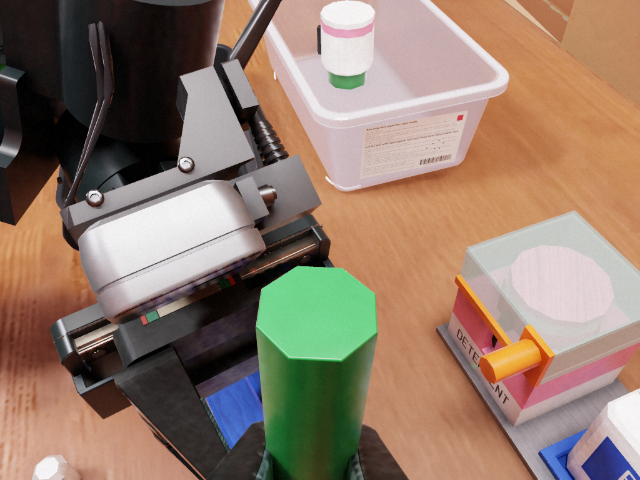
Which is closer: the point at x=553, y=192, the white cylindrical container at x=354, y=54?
point at x=553, y=192
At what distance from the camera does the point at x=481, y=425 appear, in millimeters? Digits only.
375
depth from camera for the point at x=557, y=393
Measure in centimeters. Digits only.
35.3
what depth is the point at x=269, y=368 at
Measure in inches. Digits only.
2.6
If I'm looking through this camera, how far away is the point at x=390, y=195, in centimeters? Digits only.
53.6
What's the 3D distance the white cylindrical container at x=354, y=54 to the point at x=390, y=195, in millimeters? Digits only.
193
